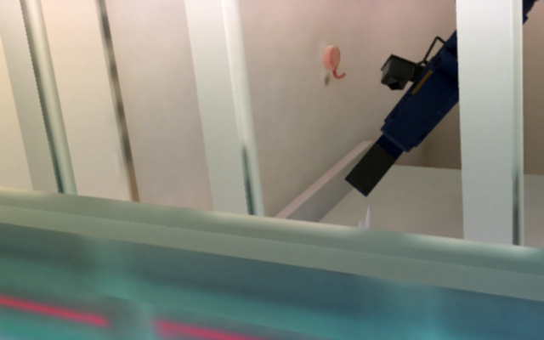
please estimate depth for the surface at (388, 167)
[centimetres] Approximately 78.9 cm.
Would you say the surface at (429, 105) sits under 100 cm away from the camera? Write 1 for yes and 0 for no. 1
From where this photo was taken, how far away is the surface at (424, 92), in centimetres? Approximately 71.5 cm.
the depth at the surface at (408, 68), in centimetres? Approximately 77.5 cm.
What's the distance to the surface at (425, 71) from the camera position, in centimetres? Approximately 76.3 cm.
Depth reading at the surface at (376, 178), in centimetres? Approximately 78.0 cm.
Let me check the distance from the surface at (424, 92) to the surface at (376, 178). [centimetres] Approximately 10.5 cm.
how about the surface at (450, 60), is it farther than 130 cm from the camera
Write 1 for yes and 0 for no. 0
